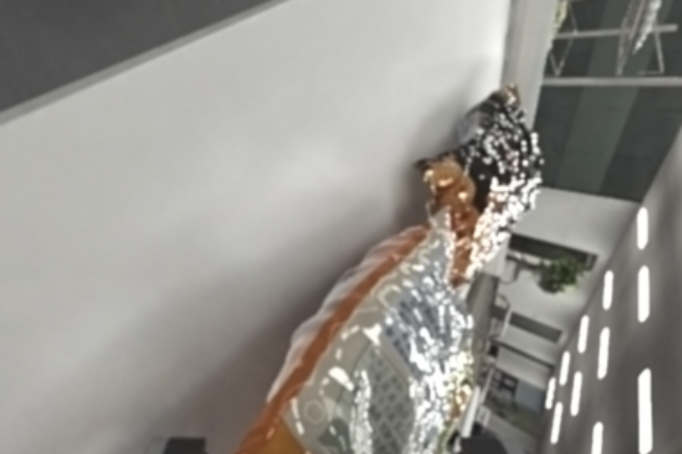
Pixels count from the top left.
Does pointing the jaws straight at the black snack bag located at (503, 160) require an upward or a downward shift in the gripper camera image?
up
For alignment with the black snack bag located at (503, 160), what lateral step should the arm take? Round it.
right: 15 centimeters
Distance of the spot at (528, 182) from the gripper fingertips? Round it.
29 centimeters
What forward advance puts the fingertips level with the black snack bag located at (503, 160)? Round it.
17 centimeters
